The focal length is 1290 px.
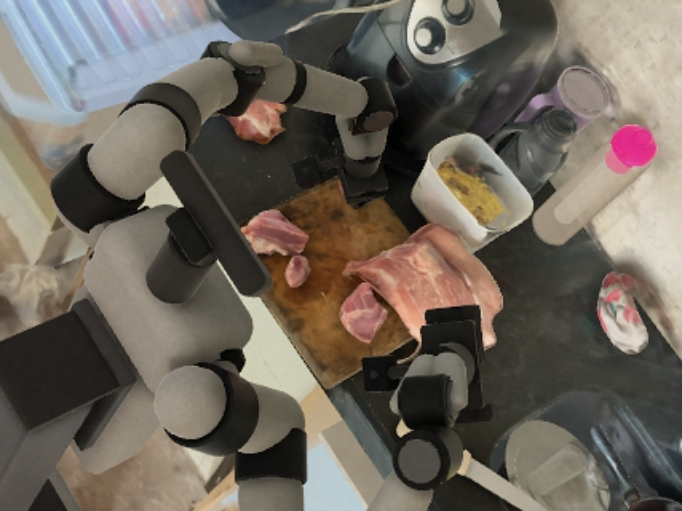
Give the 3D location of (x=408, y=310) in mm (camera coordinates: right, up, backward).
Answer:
(105, -87, -2032)

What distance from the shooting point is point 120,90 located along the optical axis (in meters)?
2.473

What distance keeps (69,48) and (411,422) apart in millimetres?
1378

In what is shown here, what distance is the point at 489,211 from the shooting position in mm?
2164

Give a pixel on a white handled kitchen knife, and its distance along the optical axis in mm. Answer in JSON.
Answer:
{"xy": [523, 503], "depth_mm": 2018}

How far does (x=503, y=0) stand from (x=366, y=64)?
27.8 centimetres

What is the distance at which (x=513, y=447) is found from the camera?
84.68 inches

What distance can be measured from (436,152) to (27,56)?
2.721 ft

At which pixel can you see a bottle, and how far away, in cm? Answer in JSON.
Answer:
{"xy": [570, 197], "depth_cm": 220.7}

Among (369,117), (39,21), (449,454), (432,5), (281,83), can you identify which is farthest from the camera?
(39,21)

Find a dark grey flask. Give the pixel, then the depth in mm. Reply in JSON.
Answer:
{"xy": [537, 166], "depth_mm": 2152}

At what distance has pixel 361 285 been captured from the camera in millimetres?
2020

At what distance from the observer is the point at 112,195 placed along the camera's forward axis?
1.482 m

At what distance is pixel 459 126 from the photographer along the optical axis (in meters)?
2.176

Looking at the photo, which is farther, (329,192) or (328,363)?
(329,192)

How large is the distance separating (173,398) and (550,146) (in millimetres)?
965

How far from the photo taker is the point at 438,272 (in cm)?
204.6

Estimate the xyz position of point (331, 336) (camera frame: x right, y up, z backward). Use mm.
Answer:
(-15, -124, -1994)

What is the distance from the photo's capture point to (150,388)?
1.511 metres

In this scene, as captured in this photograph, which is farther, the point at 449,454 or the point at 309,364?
the point at 309,364
